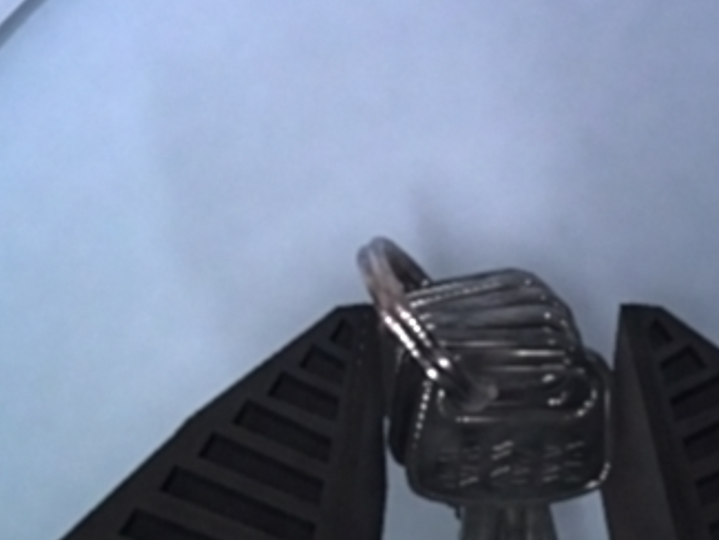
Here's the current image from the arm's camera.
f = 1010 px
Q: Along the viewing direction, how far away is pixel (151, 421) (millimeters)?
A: approx. 136 mm
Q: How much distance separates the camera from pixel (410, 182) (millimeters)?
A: approx. 119 mm
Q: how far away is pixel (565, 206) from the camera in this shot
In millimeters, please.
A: approx. 119 mm
